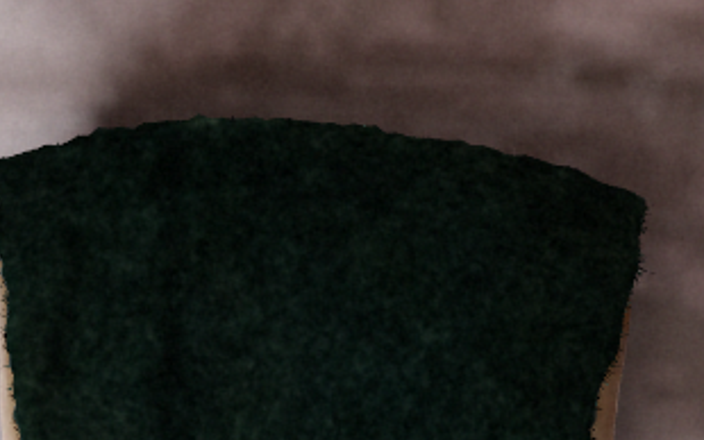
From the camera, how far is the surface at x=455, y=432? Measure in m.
0.085m
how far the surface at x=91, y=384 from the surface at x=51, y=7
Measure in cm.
4.5cm
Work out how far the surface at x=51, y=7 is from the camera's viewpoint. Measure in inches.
4.5in
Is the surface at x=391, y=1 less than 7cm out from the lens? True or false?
false
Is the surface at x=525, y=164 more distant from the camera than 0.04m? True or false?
true
